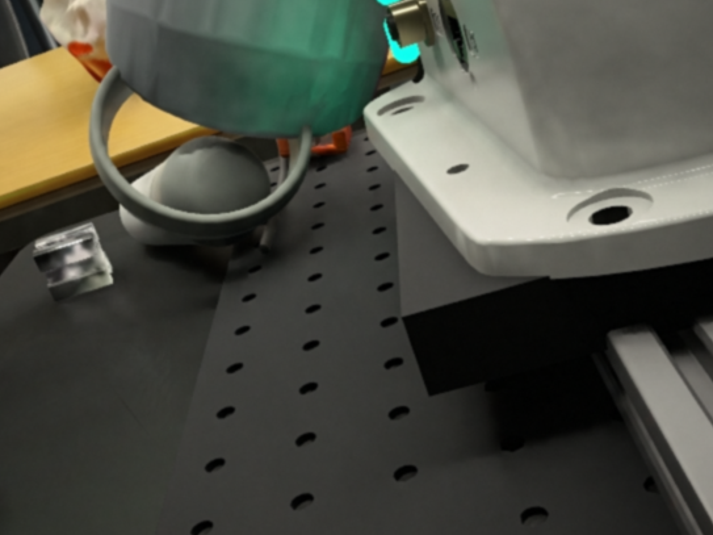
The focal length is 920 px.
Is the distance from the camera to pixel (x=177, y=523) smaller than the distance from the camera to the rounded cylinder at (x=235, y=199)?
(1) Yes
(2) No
(1) Yes
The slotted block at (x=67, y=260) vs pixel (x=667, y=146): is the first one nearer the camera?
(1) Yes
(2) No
(2) No
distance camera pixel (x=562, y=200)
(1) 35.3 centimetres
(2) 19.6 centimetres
(2) 19.6 centimetres
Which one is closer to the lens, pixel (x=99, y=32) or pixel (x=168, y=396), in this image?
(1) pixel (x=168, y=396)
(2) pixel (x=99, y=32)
(1) pixel (x=168, y=396)
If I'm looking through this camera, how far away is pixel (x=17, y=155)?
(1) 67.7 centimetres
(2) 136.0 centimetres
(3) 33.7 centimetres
(1) 67.7 centimetres
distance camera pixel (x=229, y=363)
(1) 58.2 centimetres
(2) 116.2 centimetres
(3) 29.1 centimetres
(3) 29.1 centimetres
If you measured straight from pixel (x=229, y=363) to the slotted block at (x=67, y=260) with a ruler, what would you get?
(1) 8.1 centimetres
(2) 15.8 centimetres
(2) 15.8 centimetres
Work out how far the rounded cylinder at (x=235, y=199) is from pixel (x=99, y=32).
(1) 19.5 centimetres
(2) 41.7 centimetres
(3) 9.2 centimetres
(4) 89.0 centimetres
(2) 41.7 centimetres
